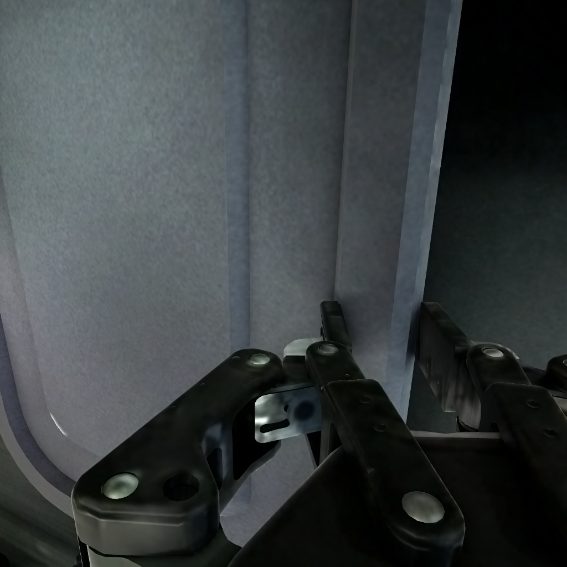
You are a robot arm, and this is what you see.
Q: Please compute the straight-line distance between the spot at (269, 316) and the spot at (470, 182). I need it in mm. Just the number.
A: 127
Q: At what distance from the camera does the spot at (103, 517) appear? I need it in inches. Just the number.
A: 2.7
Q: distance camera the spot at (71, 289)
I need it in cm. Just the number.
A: 23.7
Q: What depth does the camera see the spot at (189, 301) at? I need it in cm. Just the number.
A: 19.6
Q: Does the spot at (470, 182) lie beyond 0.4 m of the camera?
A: No
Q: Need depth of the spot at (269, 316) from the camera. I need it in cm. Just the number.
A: 18.4
